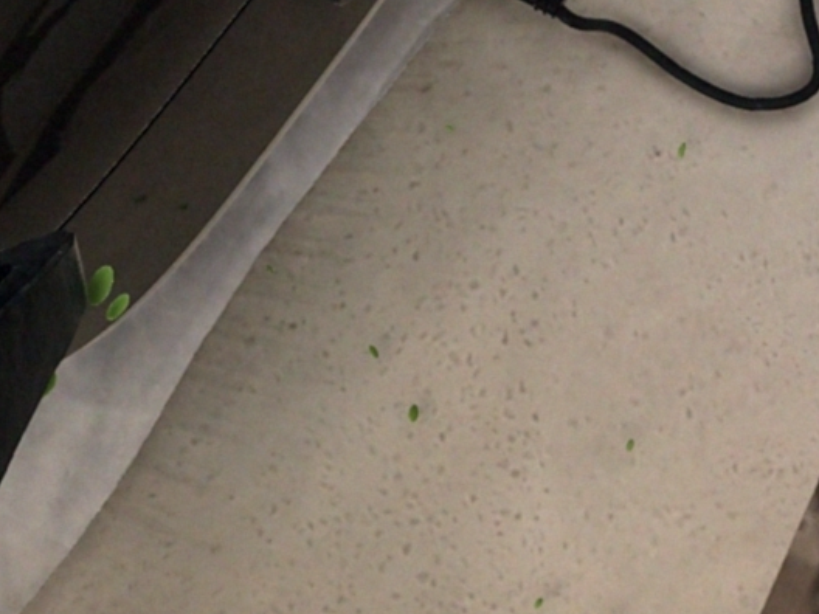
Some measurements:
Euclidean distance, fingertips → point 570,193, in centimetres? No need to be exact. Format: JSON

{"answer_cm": 30}

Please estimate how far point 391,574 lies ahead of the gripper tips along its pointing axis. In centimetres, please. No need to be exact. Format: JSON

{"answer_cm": 16}

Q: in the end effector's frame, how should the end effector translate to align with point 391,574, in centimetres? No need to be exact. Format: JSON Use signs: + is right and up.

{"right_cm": -4, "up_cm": -25}

